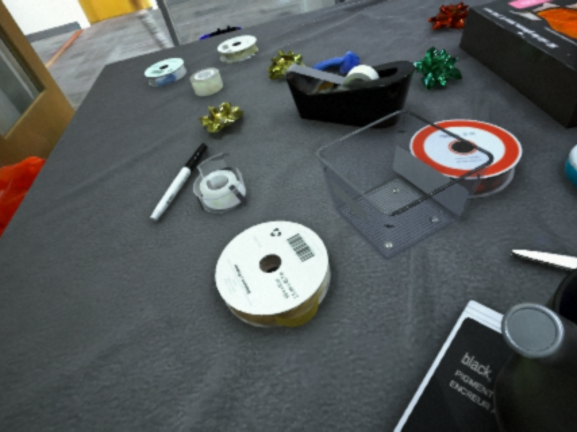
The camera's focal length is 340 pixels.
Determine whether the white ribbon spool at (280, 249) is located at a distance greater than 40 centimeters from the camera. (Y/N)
N
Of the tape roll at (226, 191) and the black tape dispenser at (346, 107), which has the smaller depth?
tape roll
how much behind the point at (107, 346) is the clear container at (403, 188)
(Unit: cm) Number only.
6.9
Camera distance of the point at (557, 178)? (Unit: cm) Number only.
33.8
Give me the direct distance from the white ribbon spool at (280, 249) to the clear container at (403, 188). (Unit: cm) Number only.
14.7
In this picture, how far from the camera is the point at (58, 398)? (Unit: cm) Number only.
26.5
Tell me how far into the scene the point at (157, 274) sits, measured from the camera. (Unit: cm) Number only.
33.8
